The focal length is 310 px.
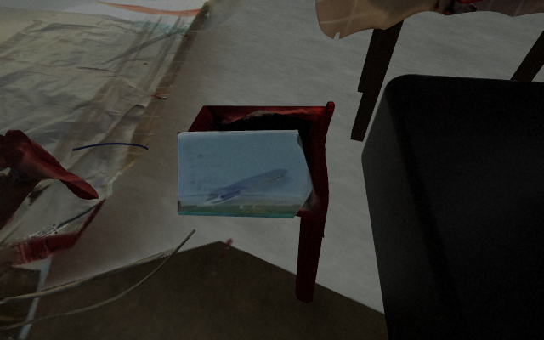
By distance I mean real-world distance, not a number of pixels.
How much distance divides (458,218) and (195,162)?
0.397m

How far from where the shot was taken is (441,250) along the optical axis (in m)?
0.401

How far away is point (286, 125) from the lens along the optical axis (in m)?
0.571

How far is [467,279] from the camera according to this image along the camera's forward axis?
37.5 cm

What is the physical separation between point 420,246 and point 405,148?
0.172 m

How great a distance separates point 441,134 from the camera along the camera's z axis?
544mm

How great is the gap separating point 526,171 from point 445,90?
0.221 m

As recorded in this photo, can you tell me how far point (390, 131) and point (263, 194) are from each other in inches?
11.66

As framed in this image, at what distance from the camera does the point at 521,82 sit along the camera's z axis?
0.655m

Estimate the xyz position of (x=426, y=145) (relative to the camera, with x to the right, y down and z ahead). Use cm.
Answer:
(26.2, -4.1, 52.5)

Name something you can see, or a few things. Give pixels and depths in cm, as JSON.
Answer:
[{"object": "notebook", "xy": [261, 168], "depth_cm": 48.9}]

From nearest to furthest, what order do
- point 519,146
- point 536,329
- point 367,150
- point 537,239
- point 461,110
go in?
point 536,329 → point 537,239 → point 519,146 → point 461,110 → point 367,150

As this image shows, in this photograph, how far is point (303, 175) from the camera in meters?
0.481

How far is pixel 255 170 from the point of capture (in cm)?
48.7

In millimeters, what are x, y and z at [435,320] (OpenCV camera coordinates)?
(202, 185, 381)

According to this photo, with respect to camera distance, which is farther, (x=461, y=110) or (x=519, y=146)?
(x=461, y=110)

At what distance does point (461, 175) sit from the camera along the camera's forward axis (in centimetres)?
48.3

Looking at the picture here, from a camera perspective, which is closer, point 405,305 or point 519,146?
point 405,305
